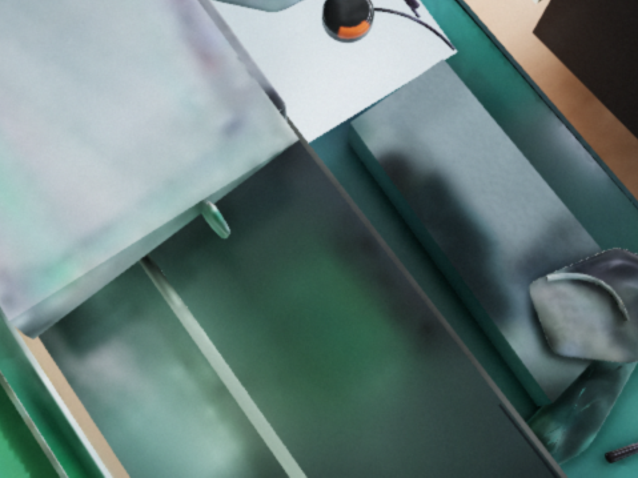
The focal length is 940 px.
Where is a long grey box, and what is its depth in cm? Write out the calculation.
Pixel: (437, 185)
Endpoints: (419, 76), (623, 362)
Size in the image = sqrt((623 - 419)^2 + (362 - 76)^2) = 351 px
True size: about 37.0 cm
Distance = focal length * true size / size in the image = 940 * 37.0 / 351 = 99.1 cm
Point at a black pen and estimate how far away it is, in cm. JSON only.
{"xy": [636, 449], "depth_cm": 98.4}
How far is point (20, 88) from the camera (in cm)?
67.4
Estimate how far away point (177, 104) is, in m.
0.681
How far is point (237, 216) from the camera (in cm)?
75.0
